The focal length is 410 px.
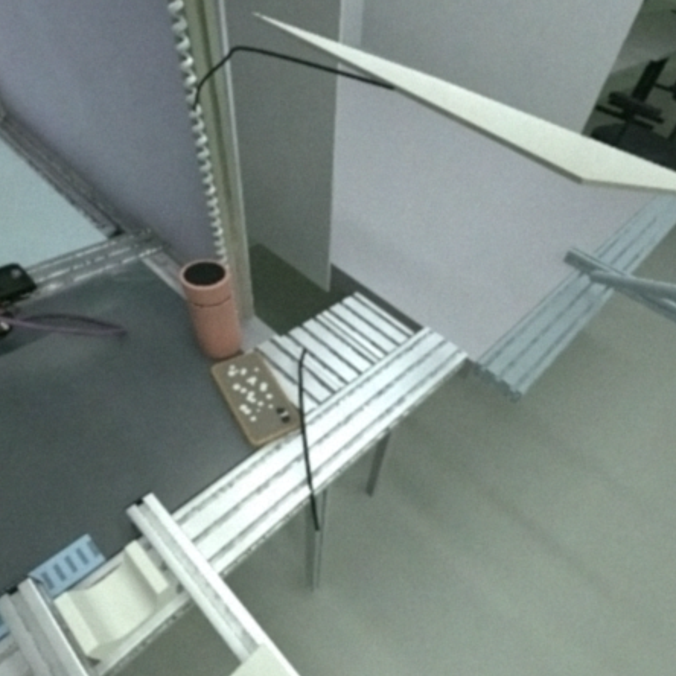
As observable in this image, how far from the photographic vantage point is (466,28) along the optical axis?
1.60 m

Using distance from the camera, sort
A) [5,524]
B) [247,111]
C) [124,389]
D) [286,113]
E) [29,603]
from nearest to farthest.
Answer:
1. [29,603]
2. [5,524]
3. [124,389]
4. [286,113]
5. [247,111]

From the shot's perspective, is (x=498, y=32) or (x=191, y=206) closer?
(x=191, y=206)

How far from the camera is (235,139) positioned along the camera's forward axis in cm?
52.7

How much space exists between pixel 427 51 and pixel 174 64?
154.1 cm

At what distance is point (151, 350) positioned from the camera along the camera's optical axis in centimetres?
64.2

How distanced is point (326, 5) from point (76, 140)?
630 millimetres

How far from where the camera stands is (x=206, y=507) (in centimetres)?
47.6

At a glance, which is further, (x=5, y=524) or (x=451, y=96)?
(x=5, y=524)

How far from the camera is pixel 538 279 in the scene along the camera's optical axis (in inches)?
33.27

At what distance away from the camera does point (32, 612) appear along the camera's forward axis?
1.236 feet

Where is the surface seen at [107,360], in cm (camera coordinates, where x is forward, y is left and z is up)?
(62.5, 32.1, -4.2)

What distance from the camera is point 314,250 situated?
848mm

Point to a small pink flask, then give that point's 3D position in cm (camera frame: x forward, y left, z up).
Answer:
(221,318), at (58.8, 15.2, 1.7)

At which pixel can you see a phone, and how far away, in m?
[267, 410], 0.562 m

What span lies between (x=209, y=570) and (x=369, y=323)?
0.45 metres

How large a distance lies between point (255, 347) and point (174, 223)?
0.28 m

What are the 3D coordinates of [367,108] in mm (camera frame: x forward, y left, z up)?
(1435, -114, 718)

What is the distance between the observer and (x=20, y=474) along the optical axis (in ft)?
1.64
